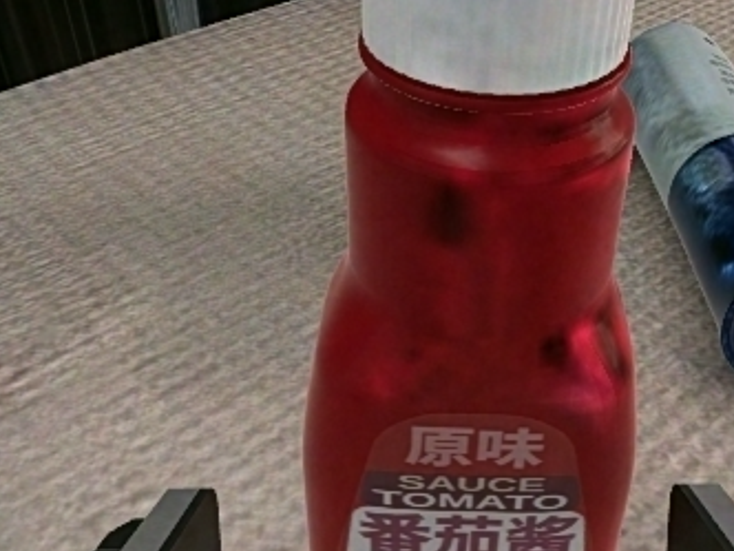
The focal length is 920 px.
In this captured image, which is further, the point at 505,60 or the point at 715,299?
the point at 715,299

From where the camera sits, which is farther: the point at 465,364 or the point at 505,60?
the point at 465,364

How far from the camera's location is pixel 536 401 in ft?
0.461

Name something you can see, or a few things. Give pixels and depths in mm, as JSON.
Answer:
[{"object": "red bottle", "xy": [443, 425], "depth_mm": 145}]

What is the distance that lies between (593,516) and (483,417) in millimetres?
34

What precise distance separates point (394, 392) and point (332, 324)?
17mm

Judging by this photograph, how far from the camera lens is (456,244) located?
12.5 cm

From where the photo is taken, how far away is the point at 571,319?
13.7 centimetres

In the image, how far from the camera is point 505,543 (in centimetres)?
16.2

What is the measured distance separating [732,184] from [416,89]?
0.190 meters

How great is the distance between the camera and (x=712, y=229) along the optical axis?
0.888 ft

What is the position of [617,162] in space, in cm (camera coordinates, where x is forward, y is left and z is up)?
(12.6, -3.5, 1.6)

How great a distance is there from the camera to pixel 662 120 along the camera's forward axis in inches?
12.87

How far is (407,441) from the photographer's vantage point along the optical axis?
0.485ft

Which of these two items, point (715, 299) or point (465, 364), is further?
point (715, 299)

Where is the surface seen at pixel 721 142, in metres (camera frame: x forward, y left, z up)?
(0.294, -0.116, 0.043)

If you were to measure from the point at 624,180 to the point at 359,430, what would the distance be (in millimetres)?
58

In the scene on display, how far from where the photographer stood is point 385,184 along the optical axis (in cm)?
12.7
